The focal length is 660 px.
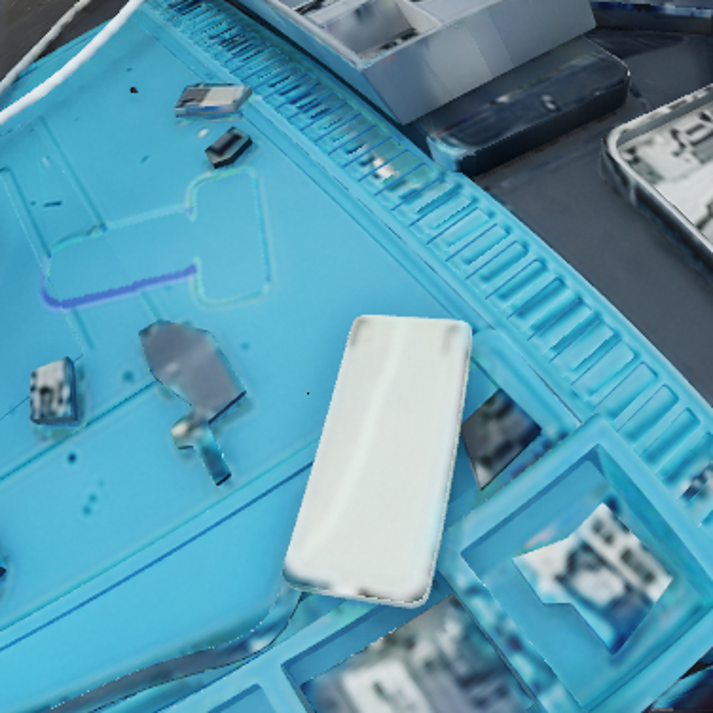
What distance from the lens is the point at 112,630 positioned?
0.124 meters

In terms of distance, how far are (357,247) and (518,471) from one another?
7.0cm

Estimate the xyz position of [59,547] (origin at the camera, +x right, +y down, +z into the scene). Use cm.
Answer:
(-6.6, 4.4, 13.4)

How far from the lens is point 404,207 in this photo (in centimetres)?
17.2

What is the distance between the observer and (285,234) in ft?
0.563

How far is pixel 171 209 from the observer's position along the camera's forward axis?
0.181 metres

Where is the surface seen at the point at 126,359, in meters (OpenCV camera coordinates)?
(-0.058, 0.001, 0.158)

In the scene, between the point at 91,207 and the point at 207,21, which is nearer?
the point at 91,207

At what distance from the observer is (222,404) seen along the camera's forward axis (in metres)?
0.145

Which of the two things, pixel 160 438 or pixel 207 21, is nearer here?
pixel 160 438

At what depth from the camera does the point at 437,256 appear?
0.161 metres

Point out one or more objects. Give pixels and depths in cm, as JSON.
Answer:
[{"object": "grey bit tray", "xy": [427, 19], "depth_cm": 16.8}]

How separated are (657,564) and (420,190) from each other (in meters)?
0.110

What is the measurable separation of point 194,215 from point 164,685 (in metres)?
0.124

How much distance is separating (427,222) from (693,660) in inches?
4.72

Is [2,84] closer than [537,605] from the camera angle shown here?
No

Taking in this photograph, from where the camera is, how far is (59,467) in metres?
0.144

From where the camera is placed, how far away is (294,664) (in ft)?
0.390
